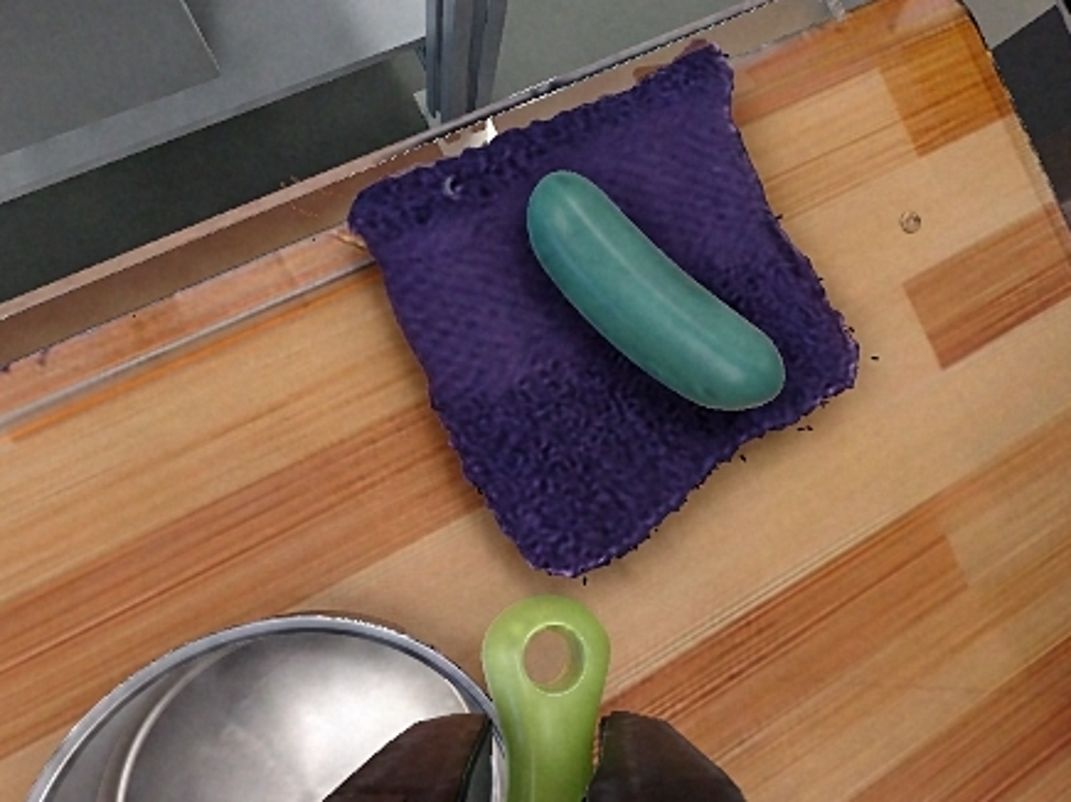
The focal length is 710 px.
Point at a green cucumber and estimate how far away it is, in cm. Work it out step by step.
Pixel: (579, 259)
Opposite edges: (529, 199), (763, 405)
Apparent size = √((763 - 529)² + (405 - 199)²) = 312 px
True size ≈ 7.1 cm
Distance = focal length · true size / apparent size = 710 · 7.1 / 312 = 16.2 cm
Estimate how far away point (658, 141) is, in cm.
18.1
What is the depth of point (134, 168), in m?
0.646
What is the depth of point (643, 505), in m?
0.173
